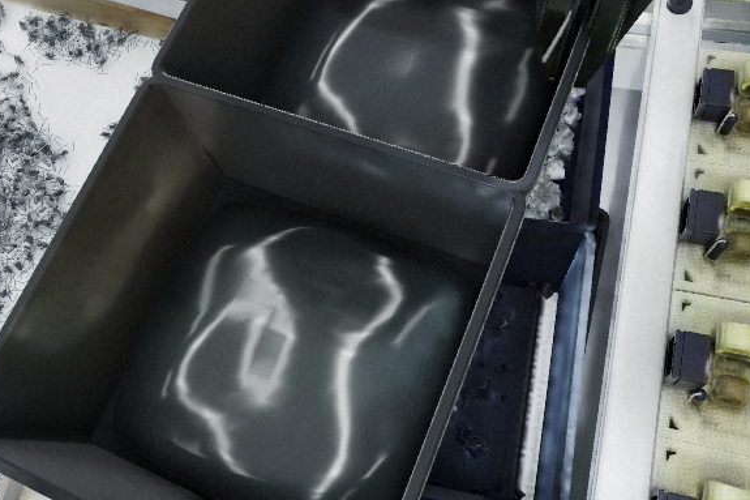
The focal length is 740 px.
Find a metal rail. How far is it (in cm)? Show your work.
Pixel: (650, 172)
Edge pixels: (626, 215), (679, 221)
Span in the image = √((679 − 626)² + (221 − 215)²) = 53 px
Actual span ≈ 2.4 cm
Depth = focal length × actual span ÷ span in the image = 740 × 2.4 ÷ 53 = 33.5 cm
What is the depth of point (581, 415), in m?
0.377
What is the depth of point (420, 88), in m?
0.255
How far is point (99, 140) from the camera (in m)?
0.476
